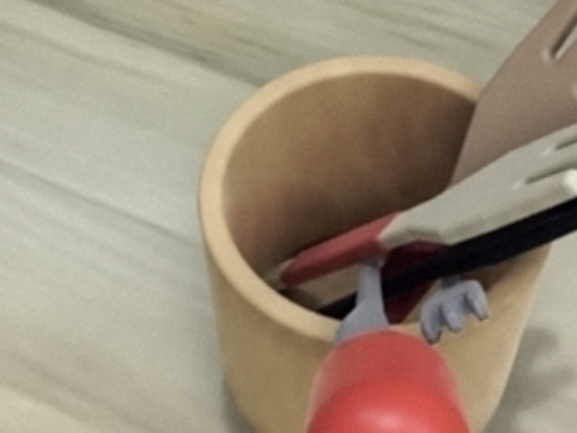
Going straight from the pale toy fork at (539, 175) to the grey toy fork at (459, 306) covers 0.8 inches.
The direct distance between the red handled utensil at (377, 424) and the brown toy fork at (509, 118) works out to 3.5 inches.
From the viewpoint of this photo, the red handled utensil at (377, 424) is 4.0 inches away.
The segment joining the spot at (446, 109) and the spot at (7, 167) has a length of 4.3 inches.
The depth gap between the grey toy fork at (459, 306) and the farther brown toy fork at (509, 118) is 1.5 inches.
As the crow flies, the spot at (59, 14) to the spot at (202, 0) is 1.4 inches.
